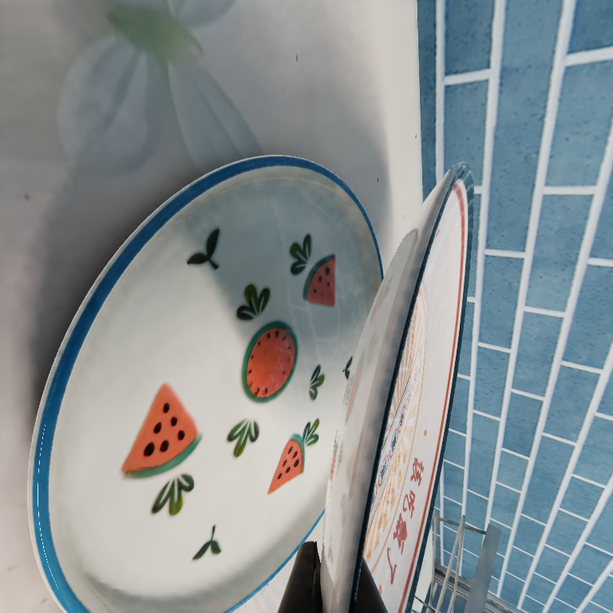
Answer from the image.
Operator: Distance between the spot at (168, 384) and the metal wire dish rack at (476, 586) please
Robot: Approximately 0.354 meters
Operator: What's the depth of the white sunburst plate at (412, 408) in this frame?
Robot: Approximately 0.173 meters
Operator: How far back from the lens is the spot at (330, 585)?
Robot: Approximately 0.060 meters
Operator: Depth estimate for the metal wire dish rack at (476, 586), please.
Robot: Approximately 0.319 meters
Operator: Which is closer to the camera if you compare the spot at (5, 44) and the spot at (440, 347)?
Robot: The spot at (5, 44)
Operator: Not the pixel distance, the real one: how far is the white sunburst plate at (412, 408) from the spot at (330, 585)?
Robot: Approximately 0.123 meters
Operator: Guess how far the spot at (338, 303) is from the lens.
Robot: Approximately 0.220 meters
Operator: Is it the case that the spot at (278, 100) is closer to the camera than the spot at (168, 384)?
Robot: No
